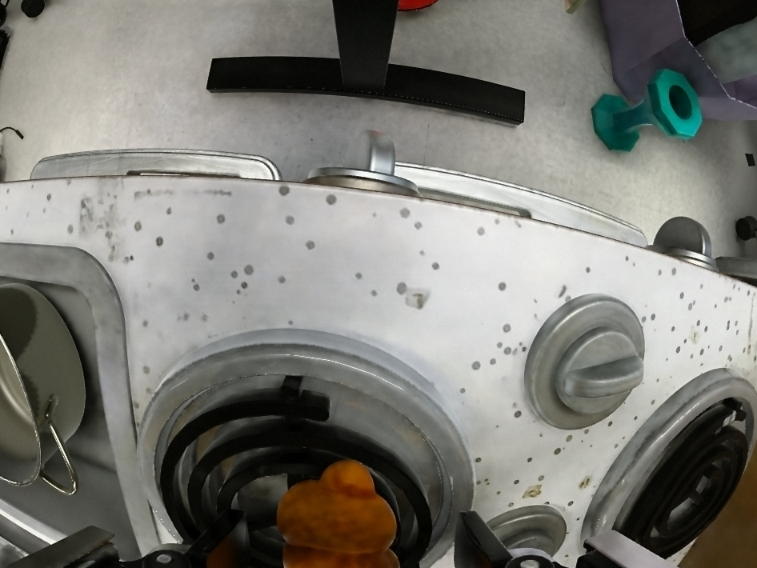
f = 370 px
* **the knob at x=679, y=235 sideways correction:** 7.5 in right
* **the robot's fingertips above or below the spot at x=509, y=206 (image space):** Below
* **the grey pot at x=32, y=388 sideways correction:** 6.6 in left
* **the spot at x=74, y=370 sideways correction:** 6.7 in left
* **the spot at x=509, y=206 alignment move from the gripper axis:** 4.1 in right, then 6.3 in up
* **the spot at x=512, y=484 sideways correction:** 2.6 in right
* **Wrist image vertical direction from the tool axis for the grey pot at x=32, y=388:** Up
